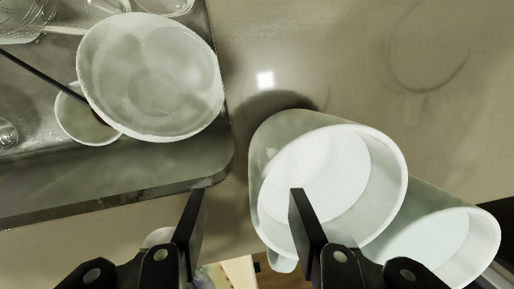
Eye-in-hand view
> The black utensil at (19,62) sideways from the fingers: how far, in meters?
Close to 0.26m to the left.
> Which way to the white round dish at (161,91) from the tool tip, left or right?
Hmm, left.
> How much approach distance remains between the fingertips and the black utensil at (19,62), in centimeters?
Something like 15cm.
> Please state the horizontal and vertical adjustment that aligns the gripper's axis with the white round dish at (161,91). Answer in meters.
Move 0.12m to the left and 0.04m up.
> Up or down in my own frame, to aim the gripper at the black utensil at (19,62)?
Shift up.
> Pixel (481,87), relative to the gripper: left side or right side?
Right for pixel (481,87).
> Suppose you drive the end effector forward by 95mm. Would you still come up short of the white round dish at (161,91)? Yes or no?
Yes.
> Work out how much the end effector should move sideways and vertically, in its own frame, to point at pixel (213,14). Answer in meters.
Go 0.02m to the left and 0.11m up.
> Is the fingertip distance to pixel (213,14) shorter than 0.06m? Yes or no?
No.
